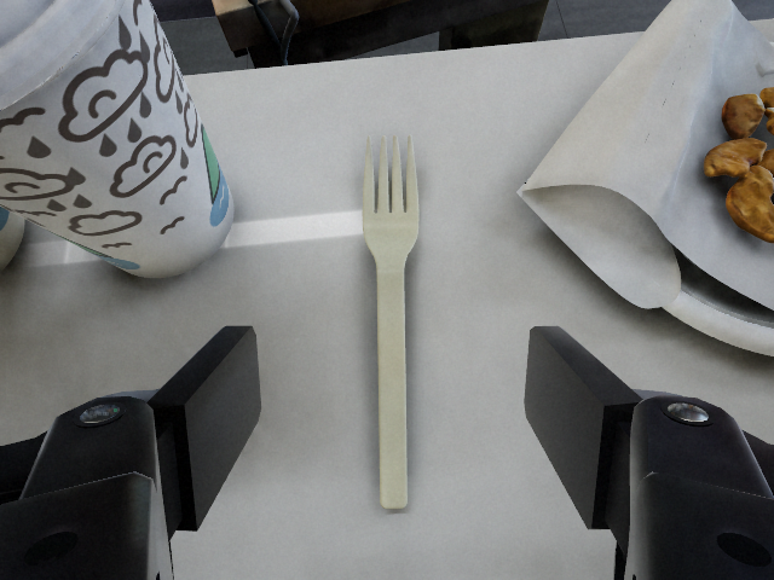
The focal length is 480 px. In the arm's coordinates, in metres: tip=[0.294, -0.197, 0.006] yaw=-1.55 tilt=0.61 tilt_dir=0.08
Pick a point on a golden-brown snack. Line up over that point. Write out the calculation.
Golden-brown snack: at (751, 112)
Going straight down, the gripper lands at: (396, 403)
Error right in the image ≈ 0.148 m
Error up in the image ≈ 0.115 m
Image right, in the arm's axes = (cos(yaw), sin(yaw)) = (cos(-1.55), sin(-1.55)) = (0.021, -1.000)
Image up, in the arm's axes = (-sin(yaw), cos(yaw)) = (1.000, 0.021)
Move = error right × image right + error up × image up = 0.148 × (0.021, -1.000) + 0.115 × (1.000, 0.021) = (0.118, -0.146) m
Target = tip + move = (0.294, -0.197) + (0.118, -0.146) = (0.412, -0.343) m
Distance to move = √(0.118² + (-0.146)²) = 0.188 m
Lined up to begin with (within 0.02 m)? 0.188 ≥ 0.02, so no
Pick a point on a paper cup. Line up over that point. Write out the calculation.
Paper cup: at (149, 157)
Going straight down, the gripper lands at: (396, 403)
Error right in the image ≈ -0.071 m
Error up in the image ≈ 0.062 m
Image right, in the arm's axes = (cos(yaw), sin(yaw)) = (cos(-1.55), sin(-1.55)) = (0.021, -1.000)
Image up, in the arm's axes = (-sin(yaw), cos(yaw)) = (1.000, 0.021)
Move = error right × image right + error up × image up = -0.071 × (0.021, -1.000) + 0.062 × (1.000, 0.021) = (0.061, 0.072) m
Target = tip + move = (0.294, -0.197) + (0.061, 0.072) = (0.355, -0.125) m
Distance to move = √(0.061² + 0.072²) = 0.094 m
Lined up to begin with (within 0.02 m)? 0.094 ≥ 0.02, so no
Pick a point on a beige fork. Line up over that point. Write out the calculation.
Beige fork: at (400, 238)
Going straight down, the gripper lands at: (396, 403)
Error right in the image ≈ 0.002 m
Error up in the image ≈ 0.069 m
Image right, in the arm's axes = (cos(yaw), sin(yaw)) = (cos(-1.55), sin(-1.55)) = (0.021, -1.000)
Image up, in the arm's axes = (-sin(yaw), cos(yaw)) = (1.000, 0.021)
Move = error right × image right + error up × image up = 0.002 × (0.021, -1.000) + 0.069 × (1.000, 0.021) = (0.069, -0.001) m
Target = tip + move = (0.294, -0.197) + (0.069, -0.001) = (0.363, -0.198) m
Distance to move = √(0.069² + (-0.001)²) = 0.069 m
Lined up to begin with (within 0.02 m)? 0.069 ≥ 0.02, so no
